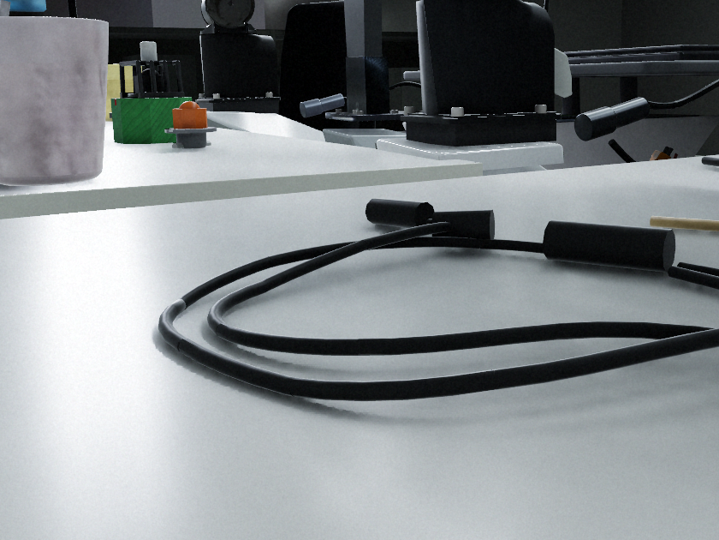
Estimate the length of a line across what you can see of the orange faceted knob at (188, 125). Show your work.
Real size ≈ 3.7 cm
Edge pixels: (179, 105), (198, 148)
Apparent size = √((198 - 179)² + (148 - 105)²) = 47 px
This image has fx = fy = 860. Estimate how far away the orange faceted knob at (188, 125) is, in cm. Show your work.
Distance = focal length · real size / apparent size = 860 · 3.7 / 47 = 67.7 cm
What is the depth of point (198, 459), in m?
0.122
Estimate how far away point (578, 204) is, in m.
0.369
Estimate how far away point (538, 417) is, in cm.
13.5
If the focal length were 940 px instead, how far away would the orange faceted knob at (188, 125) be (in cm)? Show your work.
Distance = focal length · real size / apparent size = 940 · 3.7 / 47 = 74.0 cm
